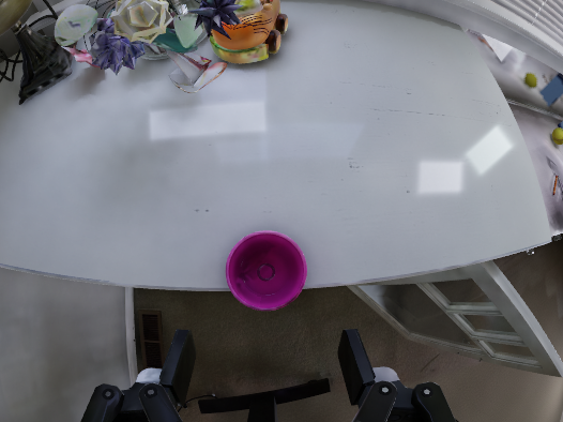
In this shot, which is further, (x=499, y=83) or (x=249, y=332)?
(x=249, y=332)

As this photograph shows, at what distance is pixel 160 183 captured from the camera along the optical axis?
23.3 cm

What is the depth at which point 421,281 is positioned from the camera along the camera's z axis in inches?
21.71

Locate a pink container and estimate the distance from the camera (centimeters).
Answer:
(265, 279), 20.9 centimeters

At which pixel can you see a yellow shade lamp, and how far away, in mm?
(46,61), 242 mm

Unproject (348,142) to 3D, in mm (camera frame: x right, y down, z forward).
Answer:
(68, -68, 256)

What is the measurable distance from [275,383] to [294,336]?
0.878 feet

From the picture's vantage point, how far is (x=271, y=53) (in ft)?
0.918

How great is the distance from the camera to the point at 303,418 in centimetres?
106.2

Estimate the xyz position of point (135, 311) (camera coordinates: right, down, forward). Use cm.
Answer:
(-75.1, 52.9, 115.9)

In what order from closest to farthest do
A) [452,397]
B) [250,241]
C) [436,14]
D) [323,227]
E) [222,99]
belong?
[250,241] < [323,227] < [222,99] < [436,14] < [452,397]

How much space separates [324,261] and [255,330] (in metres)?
1.110

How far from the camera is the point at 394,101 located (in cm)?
27.7

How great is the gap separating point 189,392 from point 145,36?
144.5cm

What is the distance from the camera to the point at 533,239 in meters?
0.241

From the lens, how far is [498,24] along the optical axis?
327 millimetres

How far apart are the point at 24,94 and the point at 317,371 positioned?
4.768 feet

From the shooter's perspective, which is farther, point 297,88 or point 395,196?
point 297,88

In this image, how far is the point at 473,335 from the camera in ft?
1.739
